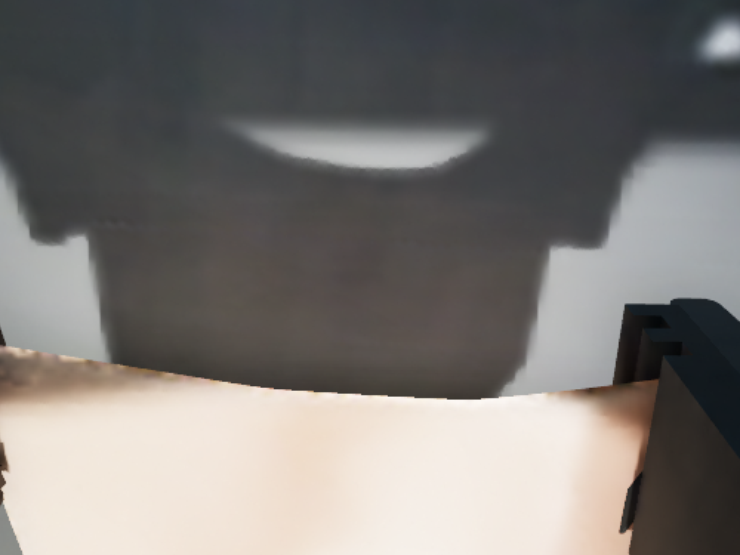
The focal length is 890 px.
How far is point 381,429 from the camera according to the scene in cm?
6.9

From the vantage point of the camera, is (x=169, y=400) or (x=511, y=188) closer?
(x=169, y=400)

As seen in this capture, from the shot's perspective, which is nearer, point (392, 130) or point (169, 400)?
point (169, 400)

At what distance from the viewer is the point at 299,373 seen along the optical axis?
9.9cm

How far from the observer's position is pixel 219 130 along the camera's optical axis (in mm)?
88

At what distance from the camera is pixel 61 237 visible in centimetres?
9.2

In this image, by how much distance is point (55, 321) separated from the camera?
0.313ft

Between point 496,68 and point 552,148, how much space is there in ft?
0.034

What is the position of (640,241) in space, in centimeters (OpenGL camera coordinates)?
(2.9, 0.4, -9.5)

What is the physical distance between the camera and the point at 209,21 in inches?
3.30

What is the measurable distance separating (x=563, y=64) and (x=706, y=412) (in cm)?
4.5

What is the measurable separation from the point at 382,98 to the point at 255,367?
0.033 meters

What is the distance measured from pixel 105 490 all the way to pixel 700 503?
0.042m

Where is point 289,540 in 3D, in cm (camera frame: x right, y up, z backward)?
(-0.7, -2.1, -7.2)

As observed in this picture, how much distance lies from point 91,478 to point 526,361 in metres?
0.052

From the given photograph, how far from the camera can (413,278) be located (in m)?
0.095

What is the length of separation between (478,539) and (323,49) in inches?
1.85

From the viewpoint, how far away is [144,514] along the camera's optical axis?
68 mm

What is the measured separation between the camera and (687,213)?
0.094m

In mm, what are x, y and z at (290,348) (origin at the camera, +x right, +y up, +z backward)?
(-9, -8, -98)

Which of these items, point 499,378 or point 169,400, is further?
point 499,378
